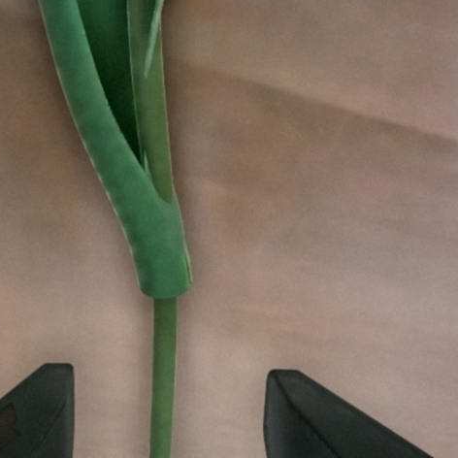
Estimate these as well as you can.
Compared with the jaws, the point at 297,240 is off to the right.
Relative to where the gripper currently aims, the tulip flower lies 0.2 inches left and 1.7 inches up.
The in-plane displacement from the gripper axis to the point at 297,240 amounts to 0.8 inches right and 0.6 inches up.
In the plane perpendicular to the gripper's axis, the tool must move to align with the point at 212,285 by 0.3 inches right and 0.3 inches up.
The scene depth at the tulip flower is 4.1 inches.
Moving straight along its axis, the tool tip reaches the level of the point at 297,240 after 0.9 inches.
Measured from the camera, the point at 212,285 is 5.2 inches away.
